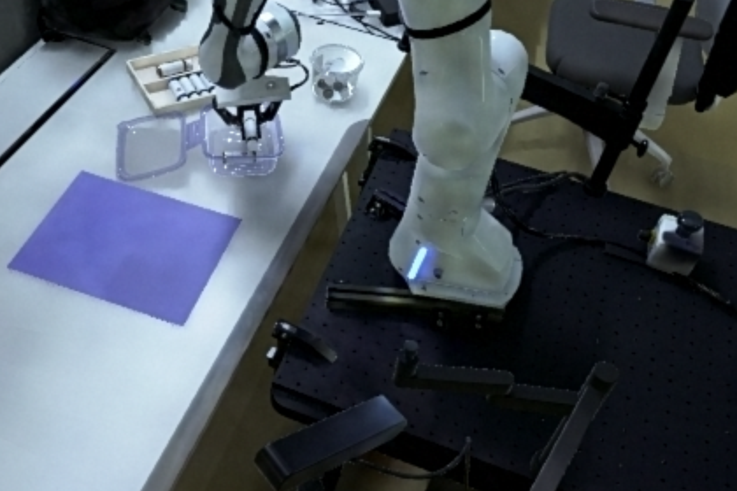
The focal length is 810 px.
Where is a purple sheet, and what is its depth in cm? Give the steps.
Pixel: (97, 223)
Endpoints: (45, 216), (211, 273)
Size in the image = sqrt((211 - 45)^2 + (273 - 216)^2) = 176 px
Actual size ≈ 32.4 cm
Depth = focal length * actual size / size in the image = 810 * 32.4 / 176 = 149.1 cm
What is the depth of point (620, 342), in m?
1.324
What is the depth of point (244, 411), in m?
2.030
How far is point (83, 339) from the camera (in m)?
1.288
